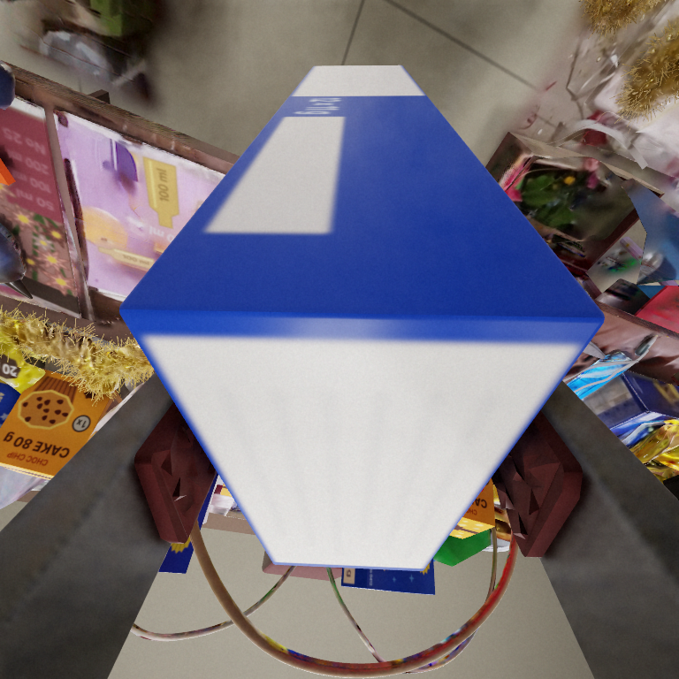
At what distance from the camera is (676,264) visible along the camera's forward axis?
665mm

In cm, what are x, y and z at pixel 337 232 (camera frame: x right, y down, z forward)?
(0.0, -1.2, 3.9)

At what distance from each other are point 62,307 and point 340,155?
0.47 meters

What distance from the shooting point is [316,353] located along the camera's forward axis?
0.106ft

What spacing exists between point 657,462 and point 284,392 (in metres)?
0.59

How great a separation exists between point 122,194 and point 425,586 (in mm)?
483

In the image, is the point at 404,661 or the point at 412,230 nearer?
the point at 412,230

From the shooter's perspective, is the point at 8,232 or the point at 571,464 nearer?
the point at 571,464

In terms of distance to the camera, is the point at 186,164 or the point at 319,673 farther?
the point at 186,164

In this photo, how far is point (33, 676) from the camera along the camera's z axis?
0.03 metres

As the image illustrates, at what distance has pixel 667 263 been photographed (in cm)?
67.3

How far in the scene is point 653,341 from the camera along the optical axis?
378 mm

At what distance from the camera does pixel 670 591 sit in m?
0.03

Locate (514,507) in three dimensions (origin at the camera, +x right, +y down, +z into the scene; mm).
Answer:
(24, 23, 46)

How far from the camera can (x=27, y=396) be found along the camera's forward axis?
1.229 feet

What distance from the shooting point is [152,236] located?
0.32m

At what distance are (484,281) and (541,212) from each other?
39.61 inches
